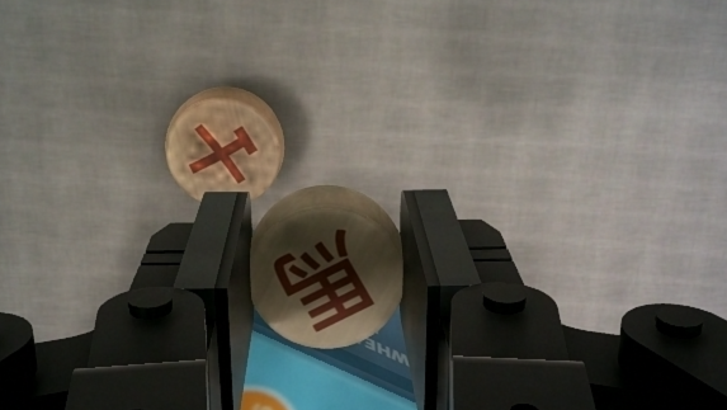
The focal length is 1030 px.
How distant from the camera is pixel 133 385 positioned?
0.091 m

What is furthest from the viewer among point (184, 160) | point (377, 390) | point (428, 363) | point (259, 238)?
point (184, 160)

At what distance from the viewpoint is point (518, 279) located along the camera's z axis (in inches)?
5.30

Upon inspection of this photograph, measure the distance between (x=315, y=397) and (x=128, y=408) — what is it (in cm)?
11.0

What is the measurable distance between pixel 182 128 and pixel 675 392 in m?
0.133

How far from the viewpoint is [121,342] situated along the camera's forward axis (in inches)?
4.26

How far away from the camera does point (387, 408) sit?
0.196 meters

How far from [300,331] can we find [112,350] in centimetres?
5.6

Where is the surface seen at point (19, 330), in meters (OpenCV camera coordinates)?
(-0.037, 0.014, 0.110)

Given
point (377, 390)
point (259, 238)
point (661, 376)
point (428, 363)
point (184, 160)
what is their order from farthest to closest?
point (184, 160) > point (377, 390) > point (259, 238) > point (428, 363) > point (661, 376)

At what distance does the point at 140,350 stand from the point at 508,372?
39 millimetres

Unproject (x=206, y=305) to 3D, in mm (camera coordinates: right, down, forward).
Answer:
(-19, 12, 123)

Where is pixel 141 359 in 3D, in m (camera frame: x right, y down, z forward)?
(-0.023, 0.016, 0.105)

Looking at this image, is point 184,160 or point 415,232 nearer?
point 415,232

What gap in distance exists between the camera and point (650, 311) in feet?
0.378

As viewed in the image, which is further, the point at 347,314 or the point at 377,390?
the point at 377,390

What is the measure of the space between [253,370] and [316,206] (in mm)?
51

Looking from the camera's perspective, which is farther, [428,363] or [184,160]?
[184,160]

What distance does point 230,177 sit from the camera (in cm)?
21.7

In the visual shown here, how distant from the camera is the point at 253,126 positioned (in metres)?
0.213

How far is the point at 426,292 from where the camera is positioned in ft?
0.408

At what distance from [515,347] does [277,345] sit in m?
0.090

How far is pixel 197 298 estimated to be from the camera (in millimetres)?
118
